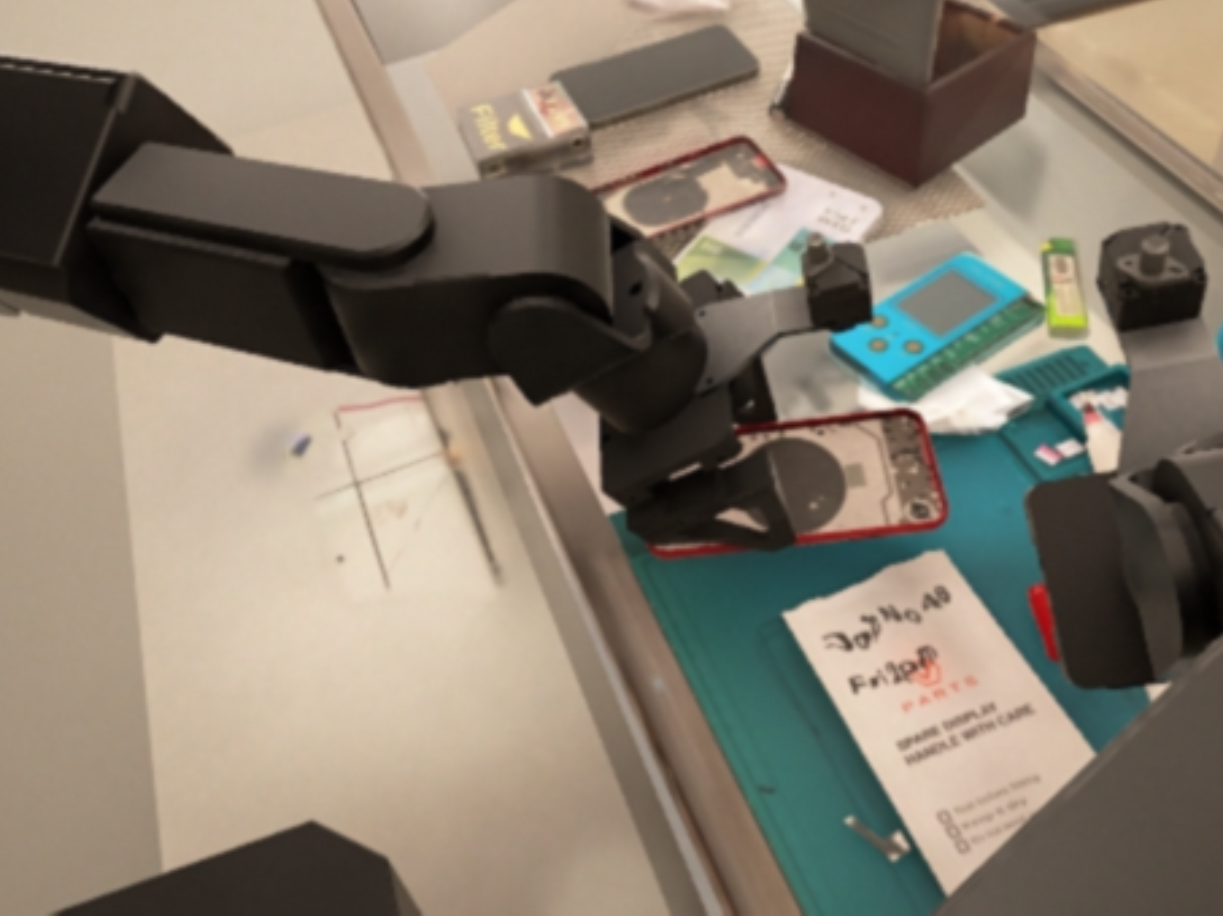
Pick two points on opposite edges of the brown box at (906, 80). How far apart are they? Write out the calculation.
Real span ~ 16.4 cm
Opposite edges: (796, 34), (1012, 124)
Span in the image = sqrt((1012 - 796)**2 + (124 - 34)**2) = 234 px
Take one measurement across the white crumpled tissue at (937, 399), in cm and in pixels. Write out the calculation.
Real span ~ 9.3 cm
Opposite edges: (859, 399), (1033, 399)
Span in the image = 1033 - 859 = 174 px
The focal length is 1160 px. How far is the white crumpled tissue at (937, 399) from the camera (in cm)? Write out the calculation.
Depth = focal length * real span / span in the image = 1160 * 9.3 / 174 = 62.0 cm
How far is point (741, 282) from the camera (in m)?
0.731
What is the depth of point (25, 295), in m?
0.499
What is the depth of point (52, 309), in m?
0.518
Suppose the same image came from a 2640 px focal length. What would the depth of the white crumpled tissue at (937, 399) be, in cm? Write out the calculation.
Depth = focal length * real span / span in the image = 2640 * 9.3 / 174 = 141.1 cm
